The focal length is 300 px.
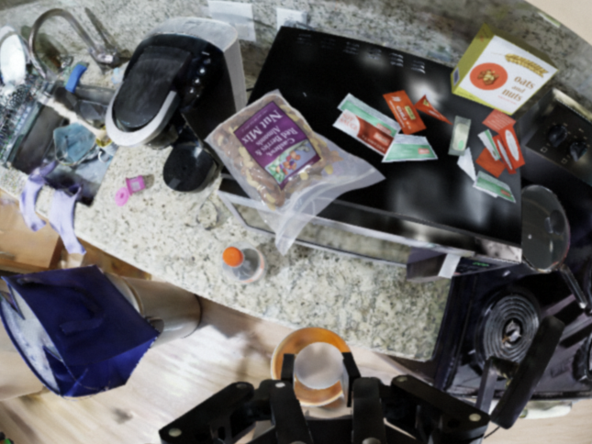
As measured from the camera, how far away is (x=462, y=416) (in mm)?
94

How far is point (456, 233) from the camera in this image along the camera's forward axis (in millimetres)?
385

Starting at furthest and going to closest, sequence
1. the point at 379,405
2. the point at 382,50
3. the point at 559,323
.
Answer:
1. the point at 382,50
2. the point at 559,323
3. the point at 379,405

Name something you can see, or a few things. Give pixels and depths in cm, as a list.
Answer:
- dish rack (17, 116): 77.7 cm
- blue tote bag (106, 341): 59.3 cm
- purple cloth (61, 199): 68.9 cm
- black coffeemaker (175, 87): 43.4 cm

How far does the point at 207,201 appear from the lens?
2.282 ft

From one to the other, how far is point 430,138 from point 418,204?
0.372ft

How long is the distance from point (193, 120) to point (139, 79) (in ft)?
0.409

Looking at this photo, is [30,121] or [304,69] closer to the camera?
[304,69]

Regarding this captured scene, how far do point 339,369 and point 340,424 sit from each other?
6.3 centimetres

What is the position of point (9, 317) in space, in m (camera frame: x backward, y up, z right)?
(-0.479, -0.253, -0.713)

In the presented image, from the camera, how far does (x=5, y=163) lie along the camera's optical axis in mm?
733

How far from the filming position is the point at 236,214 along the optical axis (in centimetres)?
50.5

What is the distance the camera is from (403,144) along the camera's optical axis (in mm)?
407

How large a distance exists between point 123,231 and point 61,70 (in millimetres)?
806

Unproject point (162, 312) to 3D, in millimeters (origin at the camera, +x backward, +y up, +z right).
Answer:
(-992, -335, -485)

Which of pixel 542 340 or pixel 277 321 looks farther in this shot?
pixel 277 321

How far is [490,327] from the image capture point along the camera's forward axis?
21.78 inches

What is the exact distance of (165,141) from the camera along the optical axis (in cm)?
49.7
